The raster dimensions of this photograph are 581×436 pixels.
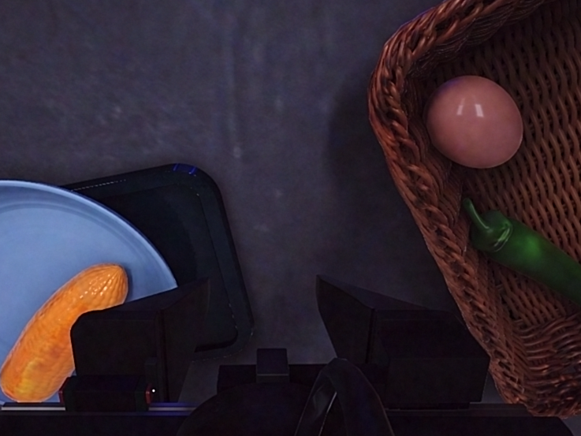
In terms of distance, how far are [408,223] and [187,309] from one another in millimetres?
187

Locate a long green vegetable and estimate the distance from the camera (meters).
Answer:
(520, 242), 0.249 meters

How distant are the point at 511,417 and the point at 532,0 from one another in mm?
183

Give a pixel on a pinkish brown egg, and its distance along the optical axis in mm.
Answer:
(483, 126), 207 mm

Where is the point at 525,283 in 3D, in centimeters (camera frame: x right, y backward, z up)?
(16.8, -30.3, -4.7)

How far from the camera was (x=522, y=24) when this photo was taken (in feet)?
0.76

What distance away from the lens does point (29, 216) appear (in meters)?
0.25

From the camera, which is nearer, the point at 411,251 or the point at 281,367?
the point at 281,367

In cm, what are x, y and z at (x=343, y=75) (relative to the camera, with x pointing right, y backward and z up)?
(3.1, -24.5, 8.7)

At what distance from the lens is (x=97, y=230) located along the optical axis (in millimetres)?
263

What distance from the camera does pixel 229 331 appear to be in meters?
0.32

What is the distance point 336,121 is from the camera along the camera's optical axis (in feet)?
0.84

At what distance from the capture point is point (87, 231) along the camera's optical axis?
26.2 cm

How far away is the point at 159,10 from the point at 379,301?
7.78 inches

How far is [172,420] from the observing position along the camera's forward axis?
0.12 m

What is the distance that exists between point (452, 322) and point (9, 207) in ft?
0.88

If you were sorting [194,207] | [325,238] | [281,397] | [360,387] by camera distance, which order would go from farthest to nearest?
[325,238] > [194,207] > [281,397] > [360,387]

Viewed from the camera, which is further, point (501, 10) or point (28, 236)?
point (28, 236)

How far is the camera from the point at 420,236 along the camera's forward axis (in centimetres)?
29.7
